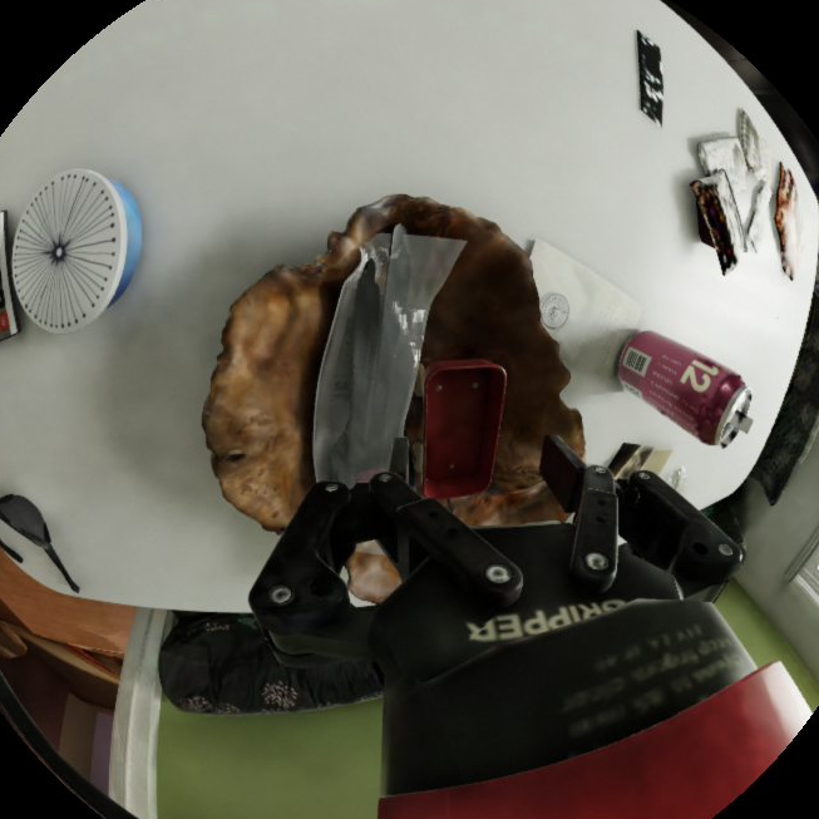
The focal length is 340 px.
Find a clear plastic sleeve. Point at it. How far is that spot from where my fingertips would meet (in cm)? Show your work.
Where the fingertips would meet: at (475, 448), depth ~ 17.0 cm
Clear plastic sleeve: at (394, 300), depth ~ 17.3 cm
Forward = object depth - fingertip depth = 17.3 - 17.0 = 0.3 cm
Right of the fingertips ~ -4.1 cm
Down from the fingertips ~ -7.7 cm
Total distance = sqrt(forward**2 + right**2 + down**2) = sqrt(0.3**2 + (-4.1)**2 + (-7.7)**2) = 8.7 cm
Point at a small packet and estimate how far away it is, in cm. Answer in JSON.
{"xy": [714, 217], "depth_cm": 19.5}
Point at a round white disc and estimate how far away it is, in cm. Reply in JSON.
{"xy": [57, 269], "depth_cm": 11.2}
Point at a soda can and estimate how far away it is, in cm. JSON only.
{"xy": [691, 400], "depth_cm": 19.9}
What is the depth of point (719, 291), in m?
0.269
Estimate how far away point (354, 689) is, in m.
0.592
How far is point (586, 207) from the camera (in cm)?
20.1
